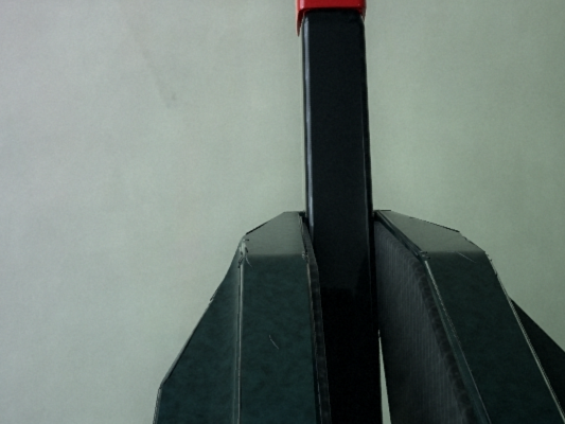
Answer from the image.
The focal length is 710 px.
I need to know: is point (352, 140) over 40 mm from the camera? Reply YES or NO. YES.
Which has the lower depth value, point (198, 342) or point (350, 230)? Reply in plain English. Point (198, 342), it seems.
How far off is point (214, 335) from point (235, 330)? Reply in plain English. roughly 3 mm
